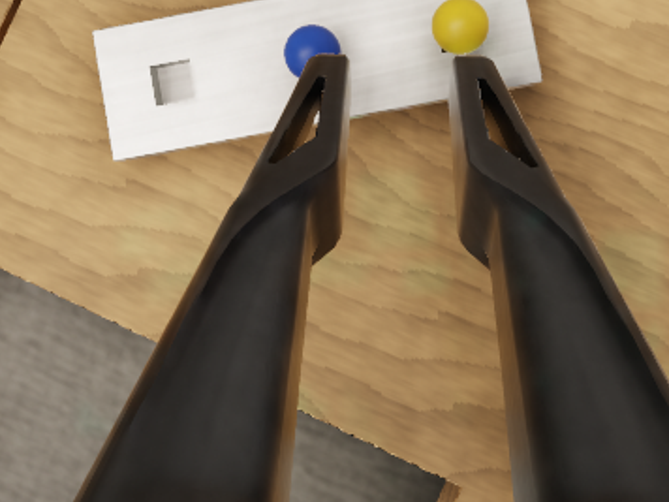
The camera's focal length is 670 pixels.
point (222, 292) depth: 0.067 meters
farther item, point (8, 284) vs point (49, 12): point (8, 284)
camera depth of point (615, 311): 0.062 meters
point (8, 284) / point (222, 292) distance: 0.110 meters
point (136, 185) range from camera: 0.129 meters
